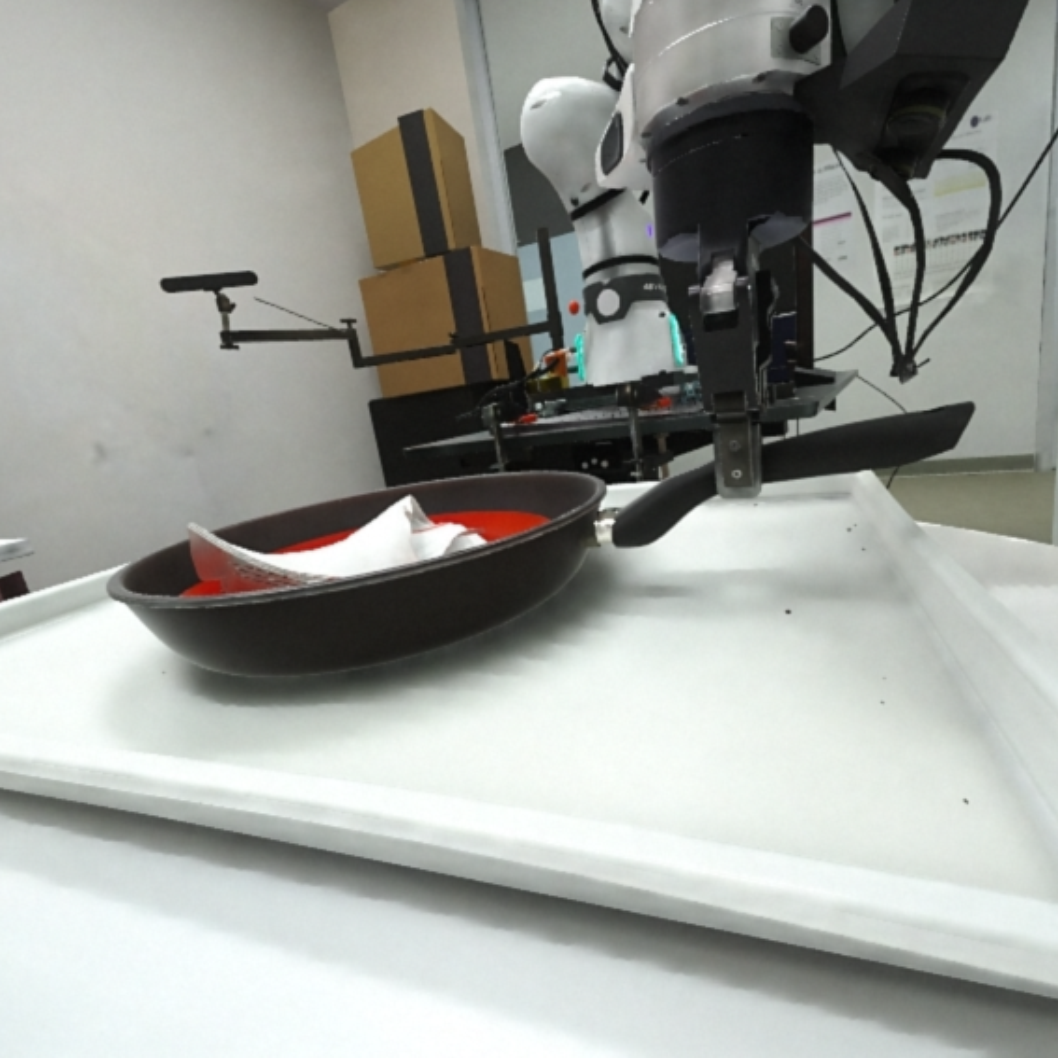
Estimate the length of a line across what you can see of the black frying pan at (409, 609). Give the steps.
Physical size: about 27.6 cm
Edges: (144, 624), (686, 515)
Apparent size = sqrt((686 - 144)^2 + (624 - 515)^2) = 553 px
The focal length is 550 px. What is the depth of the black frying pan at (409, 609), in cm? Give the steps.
Depth = focal length * physical size / apparent size = 550 * 27.6 / 553 = 27.5 cm
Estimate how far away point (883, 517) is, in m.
0.345
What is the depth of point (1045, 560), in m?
0.302
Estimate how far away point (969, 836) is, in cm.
13.9
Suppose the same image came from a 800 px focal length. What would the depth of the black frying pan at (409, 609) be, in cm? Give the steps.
Depth = focal length * physical size / apparent size = 800 * 27.6 / 553 = 39.9 cm
